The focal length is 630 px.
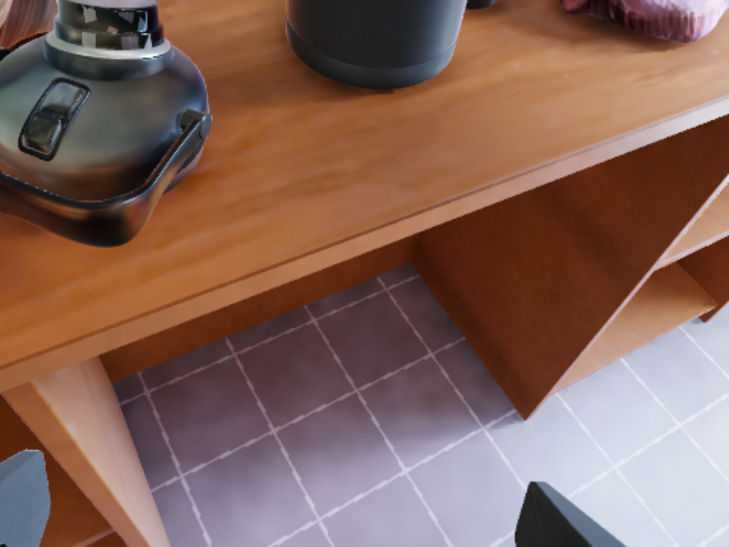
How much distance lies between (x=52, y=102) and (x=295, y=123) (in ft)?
0.51

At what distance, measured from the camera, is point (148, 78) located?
0.36 m

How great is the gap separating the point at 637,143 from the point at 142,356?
44.24 inches

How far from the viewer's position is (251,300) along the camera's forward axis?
4.532 feet

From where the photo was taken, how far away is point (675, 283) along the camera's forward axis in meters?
1.60

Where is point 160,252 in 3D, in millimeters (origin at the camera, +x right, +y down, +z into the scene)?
(-117, -12, 355)

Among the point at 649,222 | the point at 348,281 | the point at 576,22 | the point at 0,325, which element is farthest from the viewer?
the point at 348,281

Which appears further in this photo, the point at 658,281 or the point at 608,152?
the point at 658,281

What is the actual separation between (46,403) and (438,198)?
0.30 meters

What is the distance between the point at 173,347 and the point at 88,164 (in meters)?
1.09

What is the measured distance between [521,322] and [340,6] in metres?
0.98

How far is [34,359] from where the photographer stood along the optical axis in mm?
314

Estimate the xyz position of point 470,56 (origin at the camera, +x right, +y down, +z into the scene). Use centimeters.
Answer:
(8.3, -17.1, 49.8)

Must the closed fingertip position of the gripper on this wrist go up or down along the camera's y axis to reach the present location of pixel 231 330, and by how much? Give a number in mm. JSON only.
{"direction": "down", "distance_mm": 93}

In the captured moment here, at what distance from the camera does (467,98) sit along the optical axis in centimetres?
46.7

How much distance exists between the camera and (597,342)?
1465mm

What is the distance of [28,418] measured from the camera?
0.42 metres

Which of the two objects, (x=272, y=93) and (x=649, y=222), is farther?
(x=649, y=222)

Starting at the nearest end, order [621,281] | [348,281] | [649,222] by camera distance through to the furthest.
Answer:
[649,222] < [621,281] < [348,281]

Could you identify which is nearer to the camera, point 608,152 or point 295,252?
point 295,252

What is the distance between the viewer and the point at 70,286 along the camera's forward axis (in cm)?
33.5

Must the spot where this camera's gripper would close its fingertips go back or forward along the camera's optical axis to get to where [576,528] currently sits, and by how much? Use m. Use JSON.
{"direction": "back", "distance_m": 0.017}

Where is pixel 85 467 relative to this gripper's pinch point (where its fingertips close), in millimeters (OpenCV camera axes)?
(-221, 124, 408)

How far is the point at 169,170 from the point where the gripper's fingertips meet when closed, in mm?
260

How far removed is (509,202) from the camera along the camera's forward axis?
3.891 ft

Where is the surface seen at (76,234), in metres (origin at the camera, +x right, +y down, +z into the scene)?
(-0.145, -0.020, 0.311)

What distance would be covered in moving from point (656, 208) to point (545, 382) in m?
0.50
